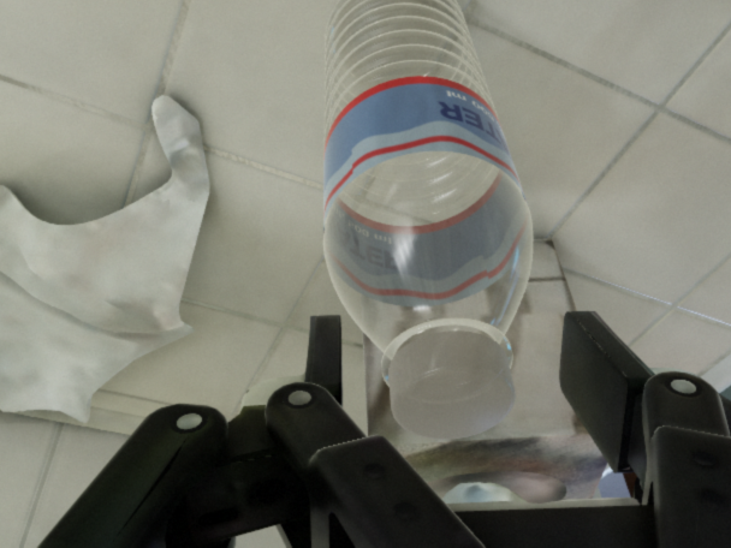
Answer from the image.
Input: Horizontal alignment with the crumpled cloth at [37, 344] requires moving which way, left or right?
1) right
2) left
Output: 2) left
Input: Sideways adjustment for the clear water bottle at [397, 100], in centimetres? Round it.
Output: 1 centimetre left.
Input: Are the gripper fingertips closer than 30 centimetres to the spot at pixel [720, 29]?
1) No
2) Yes
Output: 2) Yes
